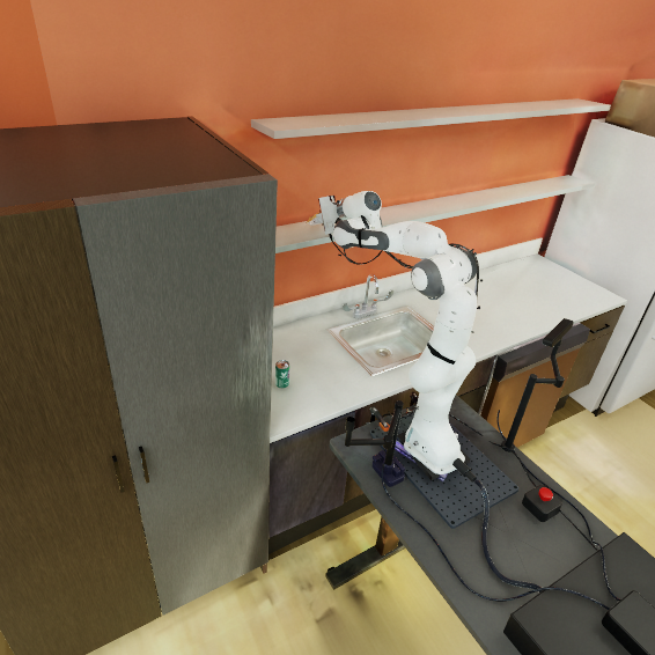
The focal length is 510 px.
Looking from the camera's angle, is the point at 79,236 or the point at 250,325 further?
the point at 250,325

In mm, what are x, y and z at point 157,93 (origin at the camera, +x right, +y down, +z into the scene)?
(-540, -749, 1598)

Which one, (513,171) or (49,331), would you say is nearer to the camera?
(49,331)

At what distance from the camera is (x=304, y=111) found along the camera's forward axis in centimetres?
189.0

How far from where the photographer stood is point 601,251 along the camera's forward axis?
2940 millimetres

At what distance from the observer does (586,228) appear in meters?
2.980

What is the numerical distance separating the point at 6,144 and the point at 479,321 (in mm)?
2052

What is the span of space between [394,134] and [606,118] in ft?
4.549

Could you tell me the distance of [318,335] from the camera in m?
2.348

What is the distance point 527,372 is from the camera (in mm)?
2482

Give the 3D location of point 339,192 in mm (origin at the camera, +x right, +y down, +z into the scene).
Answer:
(53, -582, 2174)

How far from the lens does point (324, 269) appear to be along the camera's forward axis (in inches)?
93.08

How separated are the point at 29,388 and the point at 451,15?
78.50 inches

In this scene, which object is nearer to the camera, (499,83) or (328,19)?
(328,19)

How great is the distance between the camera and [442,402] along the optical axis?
1.691 meters

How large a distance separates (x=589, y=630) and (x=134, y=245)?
4.705ft

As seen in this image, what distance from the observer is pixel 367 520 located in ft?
8.451
